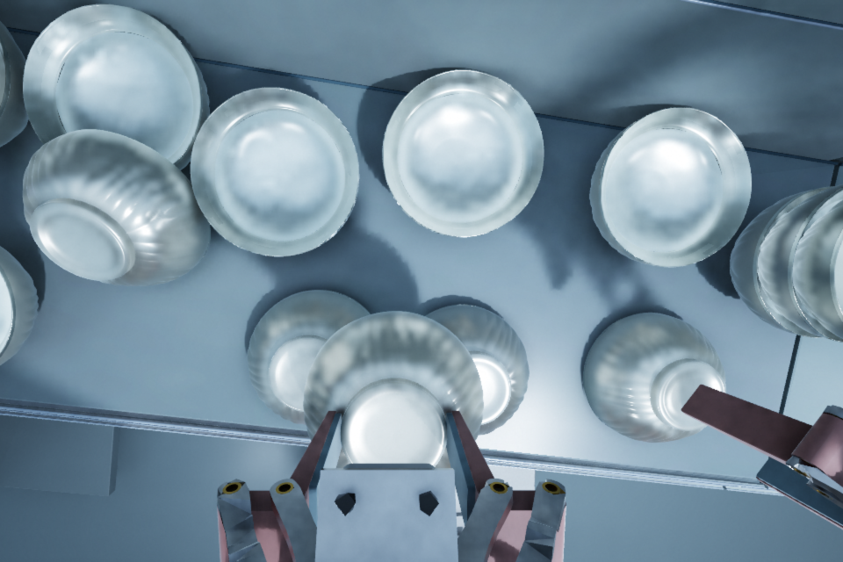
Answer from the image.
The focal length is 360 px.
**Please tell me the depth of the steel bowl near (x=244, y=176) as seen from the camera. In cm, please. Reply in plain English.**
Along the camera's viewing axis, the steel bowl near (x=244, y=176) is 27.3 centimetres out.

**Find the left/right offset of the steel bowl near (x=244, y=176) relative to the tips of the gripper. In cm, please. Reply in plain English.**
Relative to the jaws, the side-to-side position of the steel bowl near (x=244, y=176) is 11.5 centimetres left.

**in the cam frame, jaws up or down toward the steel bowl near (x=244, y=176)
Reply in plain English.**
For the fingers to point right at the steel bowl near (x=244, y=176), the wrist-cam view says move up.

